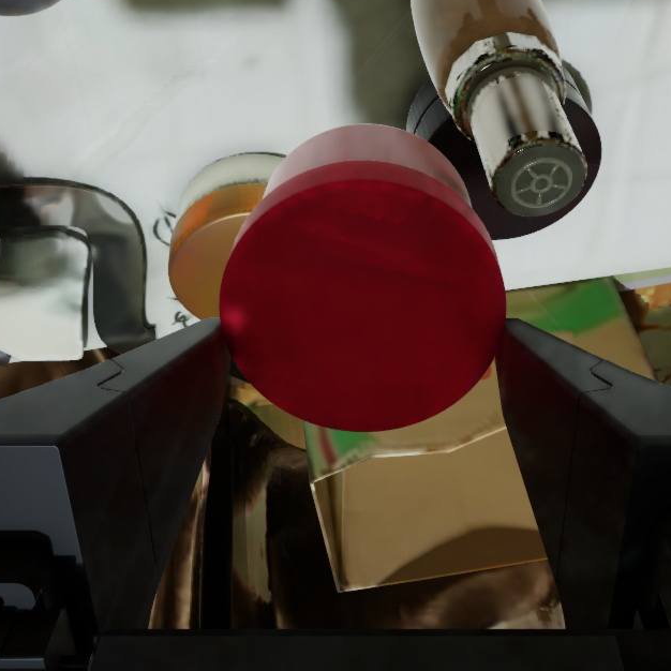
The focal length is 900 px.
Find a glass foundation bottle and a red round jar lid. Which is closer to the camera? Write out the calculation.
Glass foundation bottle: pixel (473, 29), depth ≈ 25.6 cm
Red round jar lid: pixel (384, 281), depth ≈ 16.8 cm
Compare the depths: 16.8 < 25.6
Closer to the camera: red round jar lid
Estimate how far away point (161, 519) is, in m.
0.143
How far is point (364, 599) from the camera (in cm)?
107.0
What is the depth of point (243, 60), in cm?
34.4
